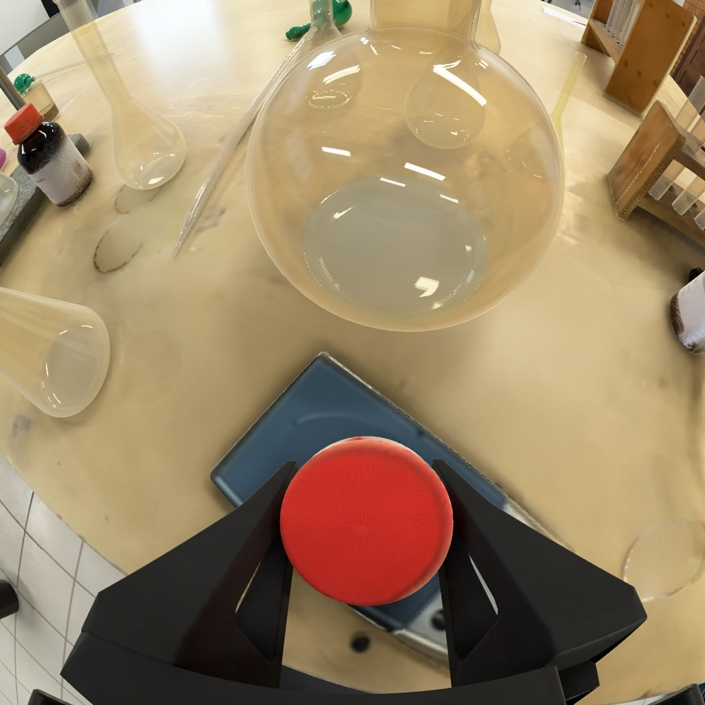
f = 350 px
What's the camera's distance to the point at [303, 437]? [m]

0.134m

What's the camera's distance to the bottle at [62, 186]? [m]

0.192m

What's the camera's distance to the empty volumetric flask at [133, 136]? [m]

0.163m

What's the camera's distance to the empty conical flask at [34, 342]? [m]

0.110m

What's the camera's distance to the large round glass flask at [412, 120]? [m]

0.069m

